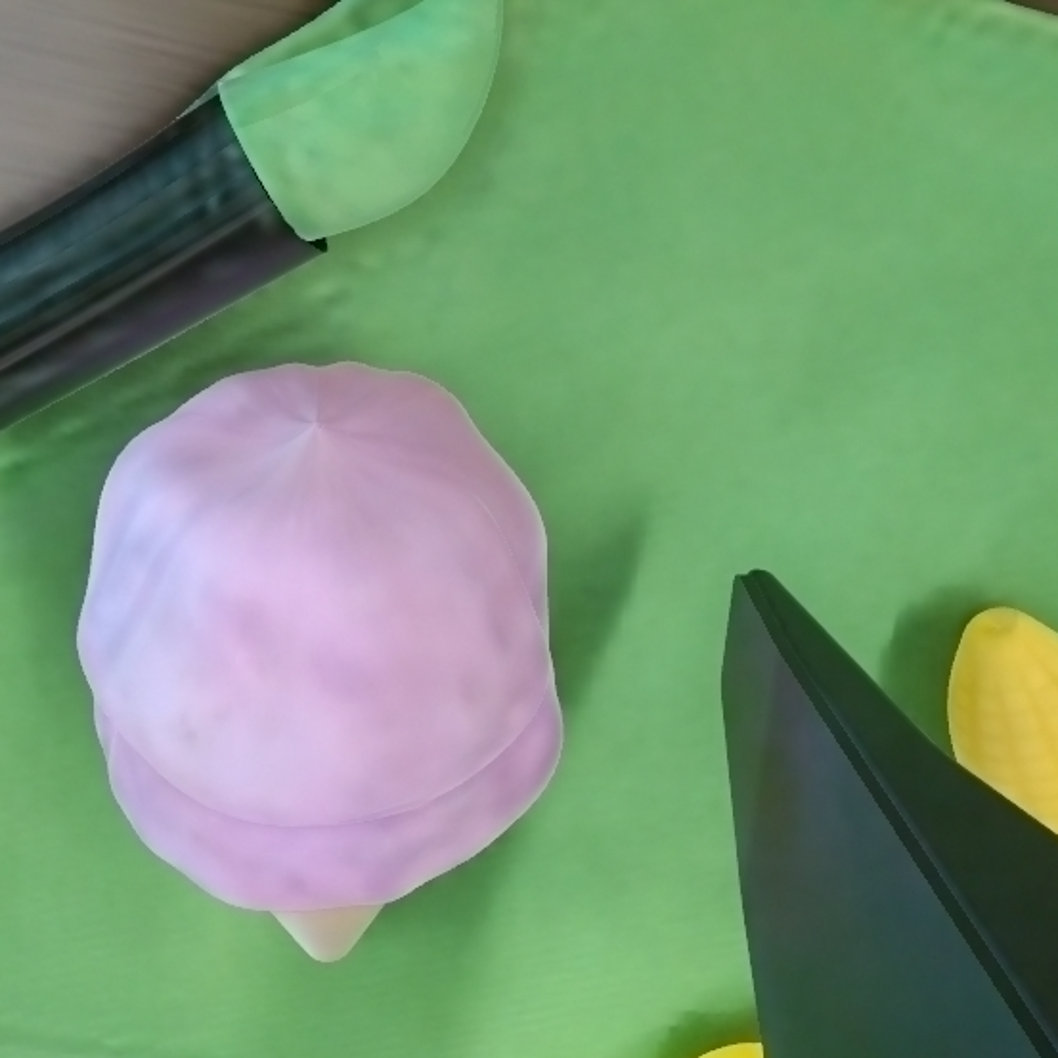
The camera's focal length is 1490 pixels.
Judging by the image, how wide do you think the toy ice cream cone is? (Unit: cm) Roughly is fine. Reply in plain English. The real-world width of the toy ice cream cone is close to 4 centimeters.
